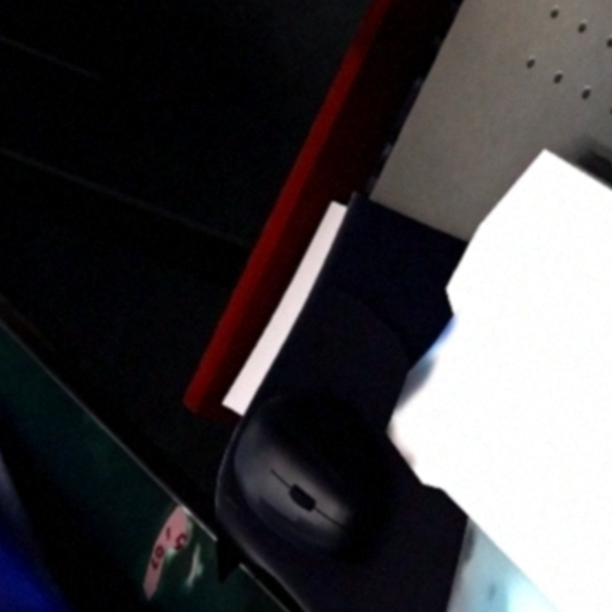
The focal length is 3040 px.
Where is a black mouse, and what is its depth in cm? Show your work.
Position in the image: (309, 488)
Opposite edges: (265, 523), (355, 434)
Size in pixels = sqrt((355 - 265)^2 + (523 - 434)^2) = 127 px
Real size ≈ 5.6 cm
Distance = focal length * real size / size in pixels = 3040 * 5.6 / 127 = 134.0 cm
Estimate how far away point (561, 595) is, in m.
1.203
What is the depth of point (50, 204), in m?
2.605
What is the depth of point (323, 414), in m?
1.366
